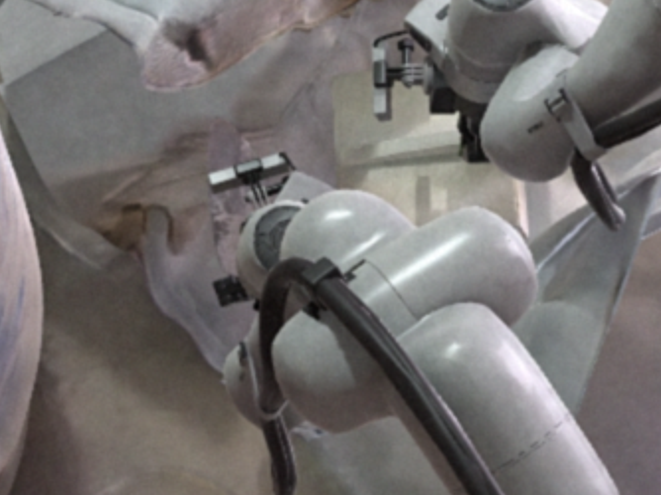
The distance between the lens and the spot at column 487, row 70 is 245 centimeters.
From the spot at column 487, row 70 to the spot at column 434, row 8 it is 11 centimeters.
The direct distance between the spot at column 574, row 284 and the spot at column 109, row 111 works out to 65 centimeters.
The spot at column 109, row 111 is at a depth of 288 centimeters.
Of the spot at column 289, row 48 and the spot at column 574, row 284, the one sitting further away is the spot at column 289, row 48.
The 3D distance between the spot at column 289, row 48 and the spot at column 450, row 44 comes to 47 centimeters.
